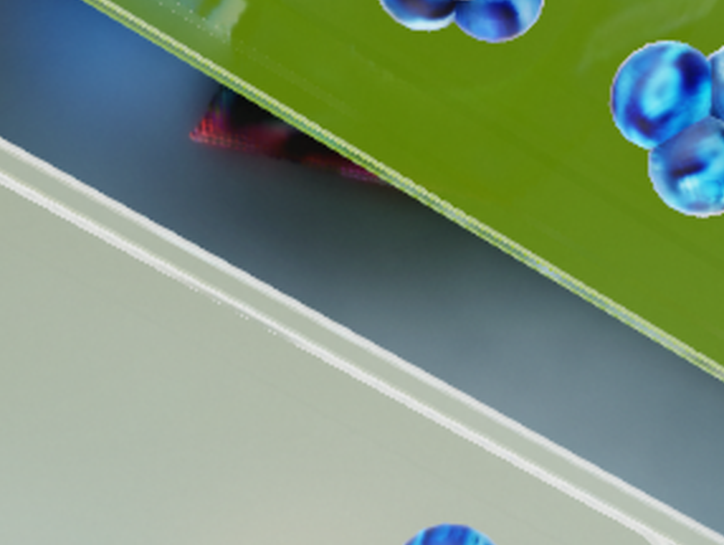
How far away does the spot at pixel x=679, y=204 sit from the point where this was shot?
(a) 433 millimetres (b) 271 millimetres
(b)
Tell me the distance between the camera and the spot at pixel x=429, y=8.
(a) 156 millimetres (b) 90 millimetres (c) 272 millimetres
(c)
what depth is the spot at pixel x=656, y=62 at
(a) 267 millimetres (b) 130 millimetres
(a)
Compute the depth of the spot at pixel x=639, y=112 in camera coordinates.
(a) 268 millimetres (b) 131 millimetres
(a)
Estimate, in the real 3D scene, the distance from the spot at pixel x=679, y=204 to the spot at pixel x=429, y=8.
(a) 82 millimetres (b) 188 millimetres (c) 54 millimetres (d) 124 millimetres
(a)
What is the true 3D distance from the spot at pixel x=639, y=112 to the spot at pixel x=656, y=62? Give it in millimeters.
13 millimetres
